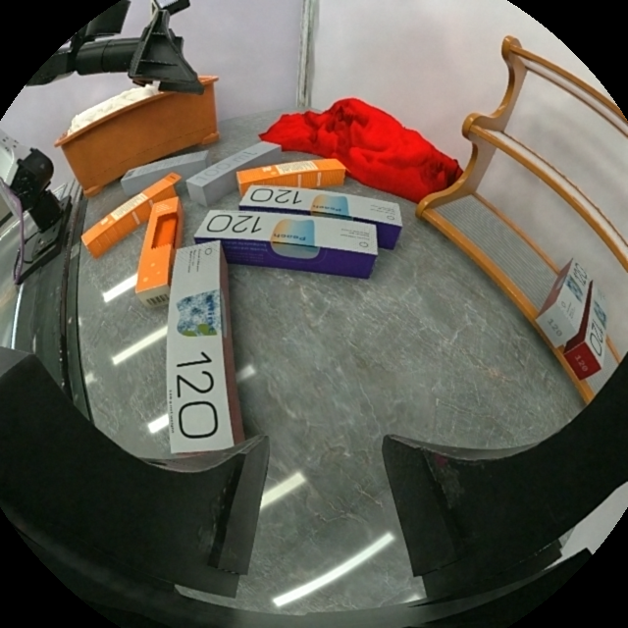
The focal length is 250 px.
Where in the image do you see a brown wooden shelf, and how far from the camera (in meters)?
(468, 226), 0.305 meters

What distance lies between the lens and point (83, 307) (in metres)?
0.226

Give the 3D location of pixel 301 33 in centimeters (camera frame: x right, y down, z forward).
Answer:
(-3.7, -84.5, 42.7)

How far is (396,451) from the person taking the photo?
8.9cm

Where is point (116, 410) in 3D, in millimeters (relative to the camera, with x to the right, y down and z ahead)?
(-185, 90, 175)

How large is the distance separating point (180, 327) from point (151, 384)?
0.229 ft

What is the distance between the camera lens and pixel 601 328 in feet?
0.587

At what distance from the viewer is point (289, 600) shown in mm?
106

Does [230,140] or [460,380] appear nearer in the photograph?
[460,380]

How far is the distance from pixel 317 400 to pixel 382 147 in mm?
391

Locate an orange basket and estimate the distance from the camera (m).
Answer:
[120,146], 0.325 m

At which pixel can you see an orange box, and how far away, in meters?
(156, 252), 0.232 meters

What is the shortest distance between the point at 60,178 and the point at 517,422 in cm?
110.3

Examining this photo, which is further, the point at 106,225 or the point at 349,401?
the point at 106,225

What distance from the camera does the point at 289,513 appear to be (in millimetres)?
150

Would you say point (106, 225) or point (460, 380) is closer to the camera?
point (460, 380)

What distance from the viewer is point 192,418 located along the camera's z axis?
5.80 inches

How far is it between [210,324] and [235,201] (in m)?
0.226

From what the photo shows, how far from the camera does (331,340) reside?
228 millimetres

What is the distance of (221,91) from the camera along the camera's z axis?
20.28 inches
